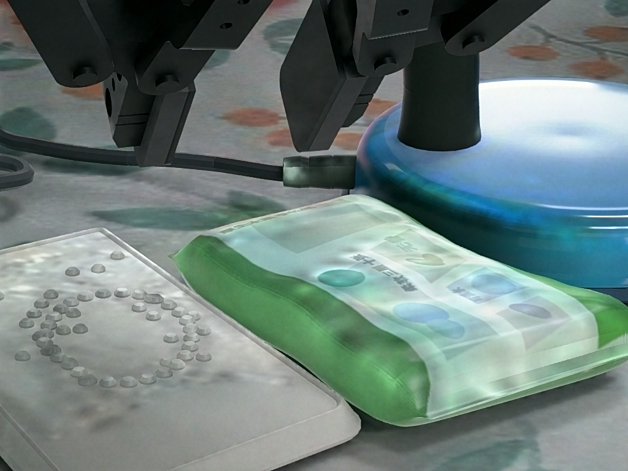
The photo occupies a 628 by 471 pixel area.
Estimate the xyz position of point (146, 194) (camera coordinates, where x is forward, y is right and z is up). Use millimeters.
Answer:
(755, -56, 14)

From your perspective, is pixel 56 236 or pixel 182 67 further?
pixel 56 236

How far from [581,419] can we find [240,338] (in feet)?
0.324

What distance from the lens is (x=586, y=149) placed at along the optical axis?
2.375 ft

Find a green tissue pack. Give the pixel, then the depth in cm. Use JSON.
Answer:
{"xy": [374, 310], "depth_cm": 61.4}

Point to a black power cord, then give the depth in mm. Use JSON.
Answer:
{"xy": [104, 157], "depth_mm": 772}

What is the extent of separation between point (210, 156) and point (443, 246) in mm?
126

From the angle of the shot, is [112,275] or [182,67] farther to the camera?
[112,275]

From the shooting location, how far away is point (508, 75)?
87.6cm

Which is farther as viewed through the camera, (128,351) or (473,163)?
(473,163)

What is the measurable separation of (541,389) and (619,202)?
93 millimetres

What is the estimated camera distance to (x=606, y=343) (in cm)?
61.9

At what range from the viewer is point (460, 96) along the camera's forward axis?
715 mm

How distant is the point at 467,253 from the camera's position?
653 mm

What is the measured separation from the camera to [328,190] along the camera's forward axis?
2.499 feet

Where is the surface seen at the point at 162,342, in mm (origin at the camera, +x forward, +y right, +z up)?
(631, -43, -30)

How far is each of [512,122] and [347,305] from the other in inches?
5.98

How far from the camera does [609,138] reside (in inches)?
28.88

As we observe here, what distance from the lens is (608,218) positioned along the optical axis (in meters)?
0.677
